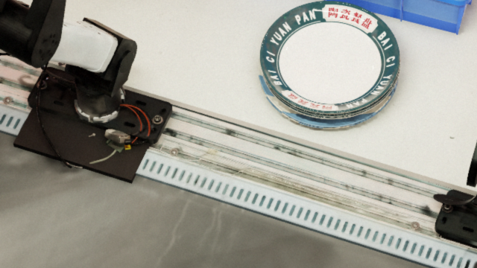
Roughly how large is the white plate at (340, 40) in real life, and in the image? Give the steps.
True size ≈ 20.0 cm
Opposite edges: (259, 57), (400, 57)
Size in the image = 400 - 259 = 141 px
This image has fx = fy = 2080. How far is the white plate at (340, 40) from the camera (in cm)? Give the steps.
Depth = focal length × true size / size in the image = 2080 × 20.0 / 141 = 295.0 cm
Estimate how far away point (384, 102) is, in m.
2.952
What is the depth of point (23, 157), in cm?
292.3
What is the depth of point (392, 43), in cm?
297.8
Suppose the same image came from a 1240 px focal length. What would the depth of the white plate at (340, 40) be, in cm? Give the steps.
Depth = focal length × true size / size in the image = 1240 × 20.0 / 141 = 175.9 cm
